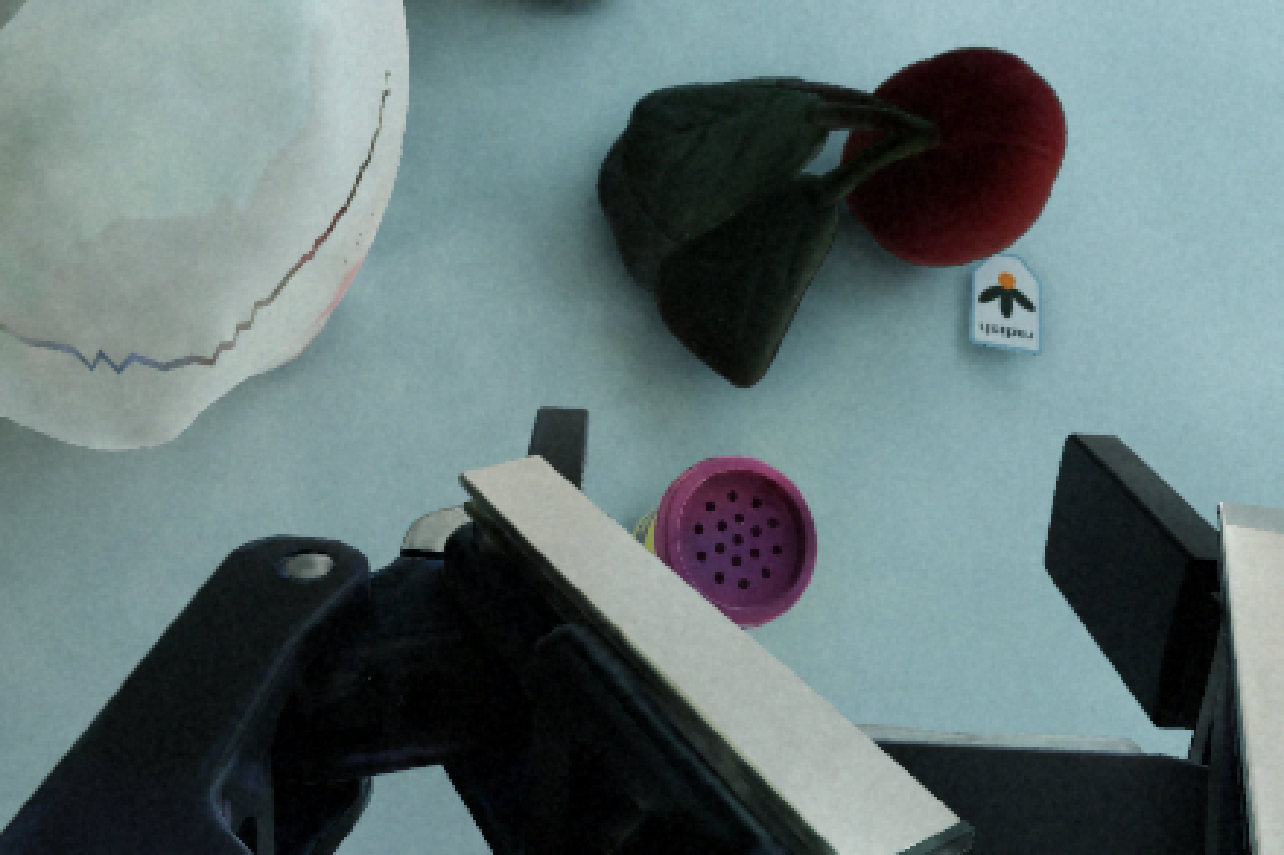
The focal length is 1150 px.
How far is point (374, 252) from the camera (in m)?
0.39
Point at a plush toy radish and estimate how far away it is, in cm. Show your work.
Pixel: (979, 144)
Endpoints: (615, 243), (1050, 195)
Span in pixels = √((1050 − 615)² + (243 − 195)²) = 438 px
Real span ≈ 15.9 cm
Depth = focal length × real span / span in pixels = 1150 × 15.9 / 438 = 41.7 cm
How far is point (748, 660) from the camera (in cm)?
8.5
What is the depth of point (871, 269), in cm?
45.9
